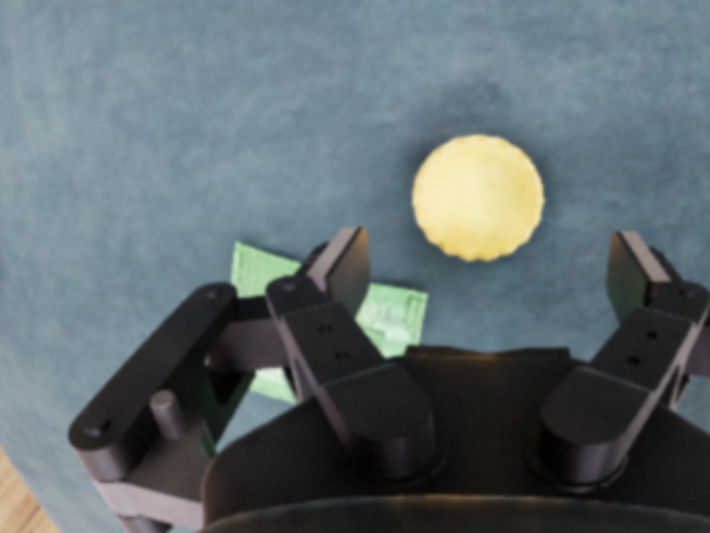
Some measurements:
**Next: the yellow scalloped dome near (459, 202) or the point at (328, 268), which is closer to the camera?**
Weighing the yellow scalloped dome near (459, 202) against the point at (328, 268) for camera distance, the nearer is the point at (328, 268).

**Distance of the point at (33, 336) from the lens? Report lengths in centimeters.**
Seen from the camera, the point at (33, 336) lies at a depth of 31.5 cm.

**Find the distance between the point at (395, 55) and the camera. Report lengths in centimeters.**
The point at (395, 55) has a depth from the camera of 17.5 cm.

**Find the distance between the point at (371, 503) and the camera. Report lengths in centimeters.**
From the lens, the point at (371, 503) is about 3.2 cm away.

